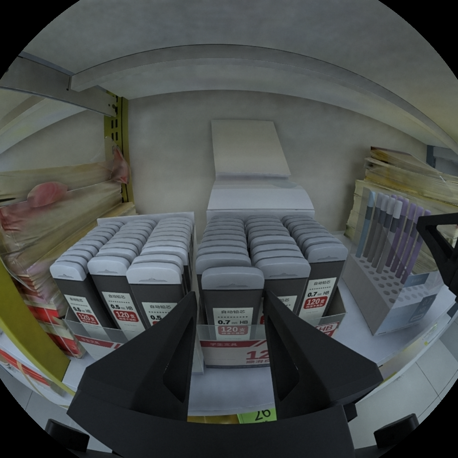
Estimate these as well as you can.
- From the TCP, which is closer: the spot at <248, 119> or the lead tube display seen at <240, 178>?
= lead tube display seen at <240, 178>
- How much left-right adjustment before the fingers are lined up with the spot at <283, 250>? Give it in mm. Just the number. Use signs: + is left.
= -33
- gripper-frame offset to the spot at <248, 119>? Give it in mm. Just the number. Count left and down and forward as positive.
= -37, -139, +290
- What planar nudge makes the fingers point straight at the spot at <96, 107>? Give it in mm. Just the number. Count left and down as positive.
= +196, -168
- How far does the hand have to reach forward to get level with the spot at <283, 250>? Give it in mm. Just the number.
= 16
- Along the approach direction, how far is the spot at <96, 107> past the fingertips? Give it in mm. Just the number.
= 168
